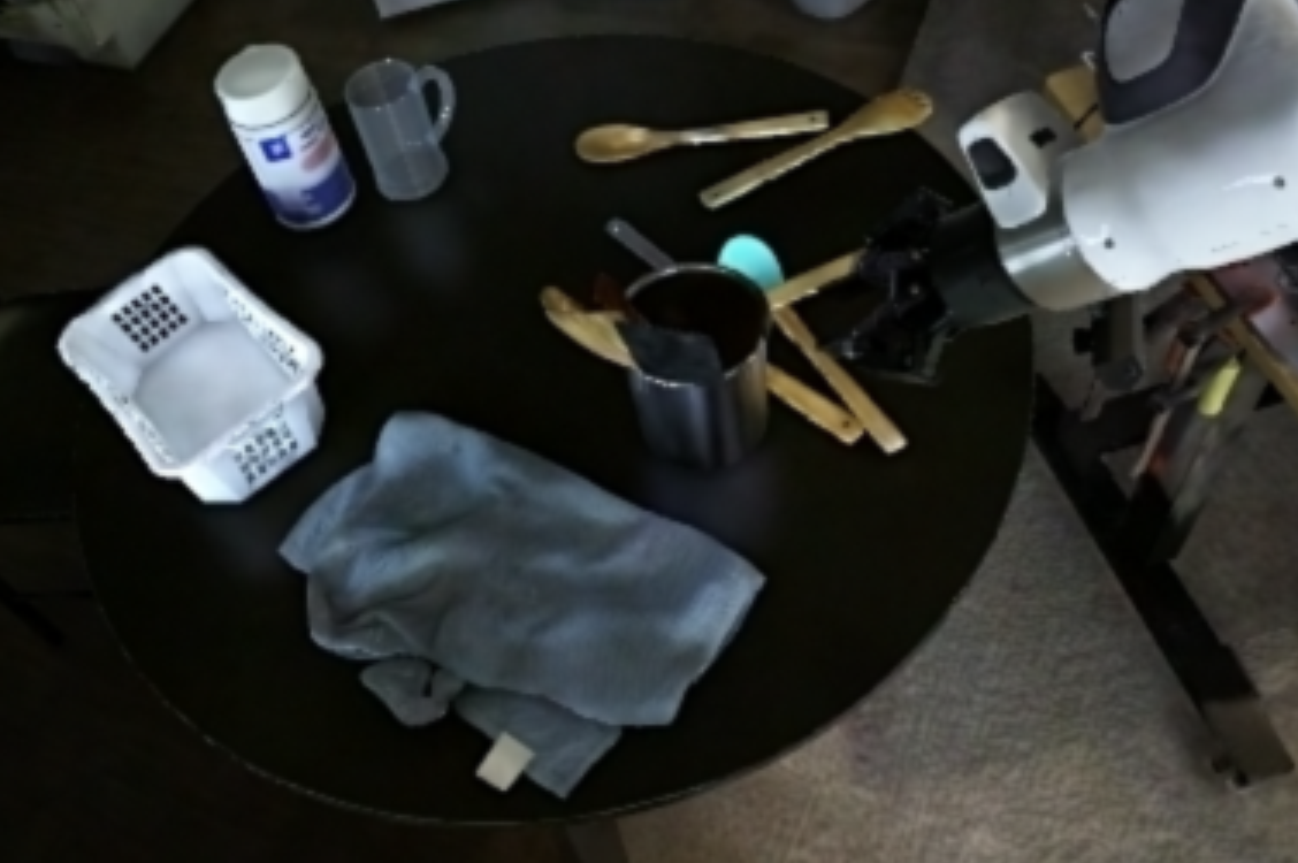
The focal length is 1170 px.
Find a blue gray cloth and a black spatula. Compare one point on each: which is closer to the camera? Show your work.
Blue gray cloth: pixel (467, 550), depth ≈ 112.6 cm
Black spatula: pixel (640, 343), depth ≈ 95.2 cm
Compare the depths: 95.2 < 112.6
Answer: black spatula
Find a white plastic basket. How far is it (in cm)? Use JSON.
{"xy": [205, 412], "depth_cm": 133.8}
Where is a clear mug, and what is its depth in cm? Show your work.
Position in the image: (384, 136)
Edge pixels: (400, 62), (400, 200)
Apparent span = 200 - 62 = 138 px
Real span ≈ 16.7 cm
Distance from the camera = focal length * real span / apparent span = 1170 * 16.7 / 138 = 141.6 cm
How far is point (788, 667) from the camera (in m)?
1.02
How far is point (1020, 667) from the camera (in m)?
1.71
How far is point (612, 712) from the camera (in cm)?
101.2
